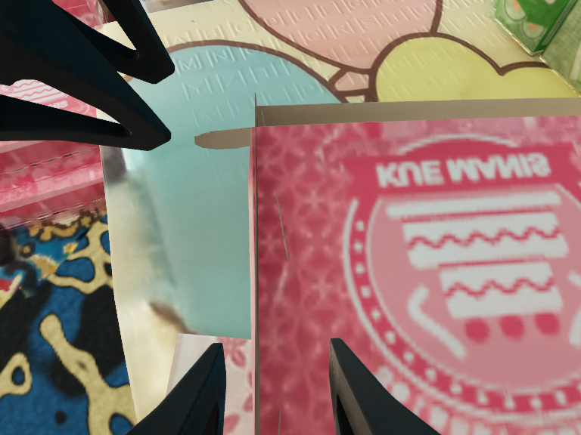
Estimate the distance from the camera to the point at 503,11. Reply in plain English.

In camera coordinates, the point at 503,11 has a depth of 32.1cm.

Estimate the distance from the camera to the point at 577,124. Reply in plain English.

In camera coordinates, the point at 577,124 has a depth of 17.9cm.

Estimate the distance from the camera to the point at 12,66. Reply in plain English.

In camera coordinates, the point at 12,66 has a depth of 9.7cm.

